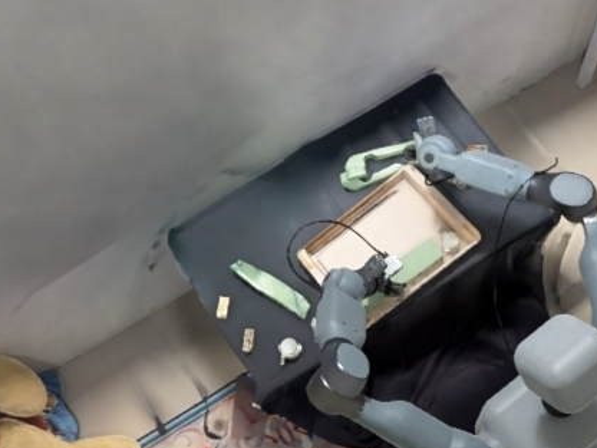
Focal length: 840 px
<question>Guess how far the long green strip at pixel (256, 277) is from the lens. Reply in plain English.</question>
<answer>About 2.26 m.</answer>
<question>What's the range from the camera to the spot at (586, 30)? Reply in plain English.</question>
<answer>I'd say 2.85 m.</answer>
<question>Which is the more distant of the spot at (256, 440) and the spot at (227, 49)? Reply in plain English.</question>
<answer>It's the spot at (256, 440).</answer>
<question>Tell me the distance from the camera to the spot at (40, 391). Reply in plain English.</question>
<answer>Roughly 2.37 m from the viewpoint.</answer>
